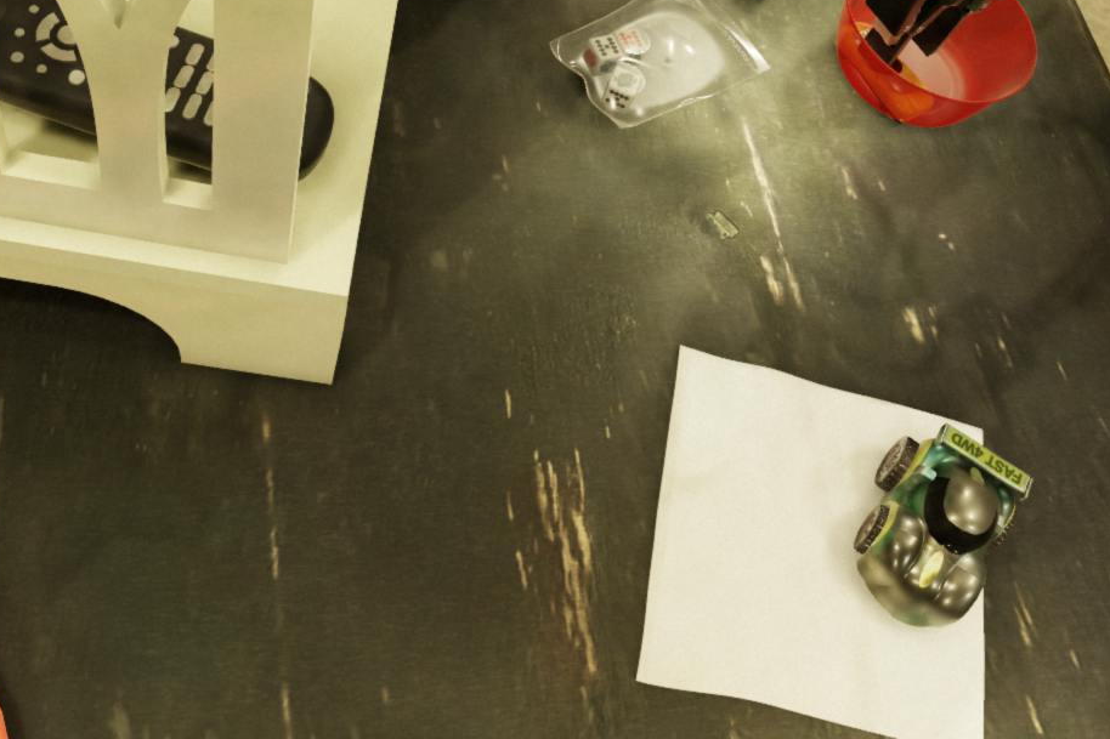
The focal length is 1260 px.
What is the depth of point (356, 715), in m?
0.52
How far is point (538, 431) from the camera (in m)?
0.60
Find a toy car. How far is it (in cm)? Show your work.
Position in the image: (967, 489)
Edges: (888, 612), (973, 440)
Size in pixels = sqrt((973 - 888)^2 + (612 - 440)^2) = 192 px
Real size ≈ 9.0 cm
Distance from the camera = focal length * real size / size in pixels = 1260 * 9.0 / 192 = 59.1 cm
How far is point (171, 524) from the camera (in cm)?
53.7
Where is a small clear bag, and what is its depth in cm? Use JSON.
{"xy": [627, 51], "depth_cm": 70.0}
